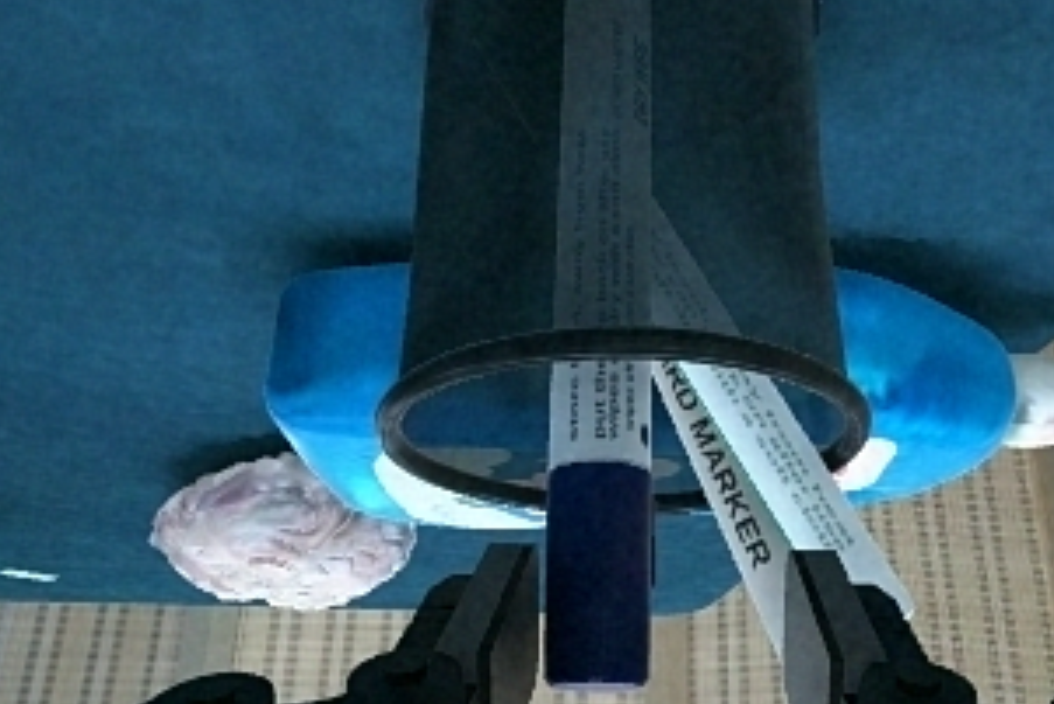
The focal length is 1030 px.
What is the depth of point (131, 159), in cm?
27.2
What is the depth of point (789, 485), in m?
0.19
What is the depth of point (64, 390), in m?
0.42
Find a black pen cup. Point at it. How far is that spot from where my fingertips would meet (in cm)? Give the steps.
Where the fingertips would meet: at (661, 623), depth ≈ 15.0 cm
Black pen cup: at (537, 236), depth ≈ 15.8 cm
Forward = object depth - fingertip depth = 15.8 - 15.0 = 0.8 cm
Right of the fingertips ≈ -1.9 cm
Down from the fingertips ≈ -5.7 cm
Total distance = √(forward² + right² + down²) = √(0.8² + (-1.9)² + (-5.7)²) = 6.1 cm
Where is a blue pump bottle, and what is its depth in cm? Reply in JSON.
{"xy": [919, 411], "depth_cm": 30.2}
